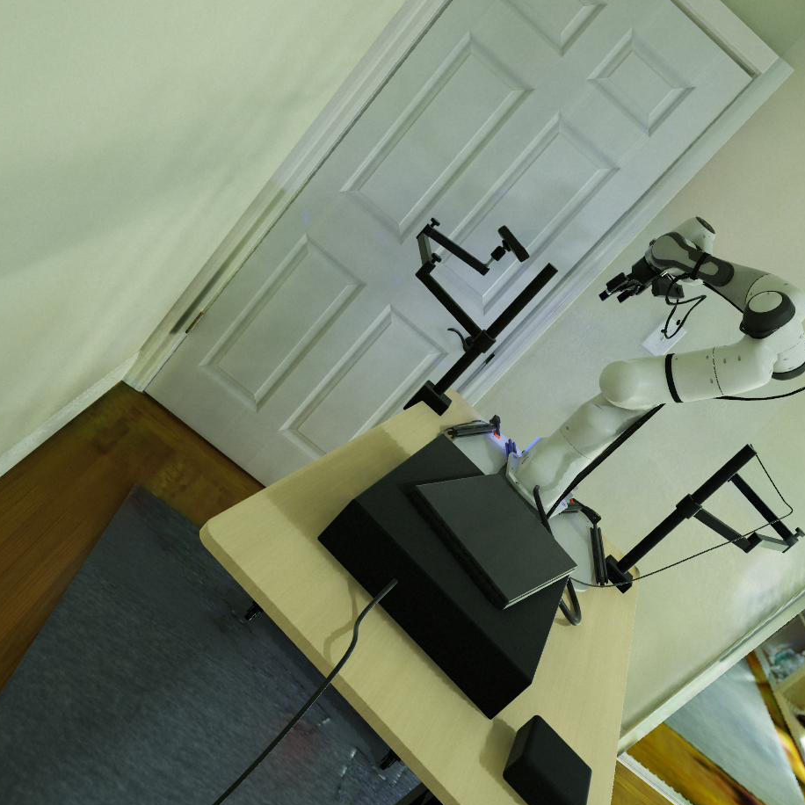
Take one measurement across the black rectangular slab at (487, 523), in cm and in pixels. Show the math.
Physical size ≈ 23.2 cm
Edge pixels: (452, 479), (540, 589)
Apparent size = √((540 − 452)² + (589 − 479)²) = 141 px
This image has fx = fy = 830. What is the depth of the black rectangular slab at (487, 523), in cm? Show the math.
Distance = focal length × physical size ÷ apparent size = 830 × 23.2 ÷ 141 = 136.6 cm
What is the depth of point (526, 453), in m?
2.005
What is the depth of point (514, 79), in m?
2.453
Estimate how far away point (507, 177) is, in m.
2.540
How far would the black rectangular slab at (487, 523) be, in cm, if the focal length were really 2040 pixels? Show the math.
Distance = focal length × physical size ÷ apparent size = 2040 × 23.2 ÷ 141 = 335.7 cm
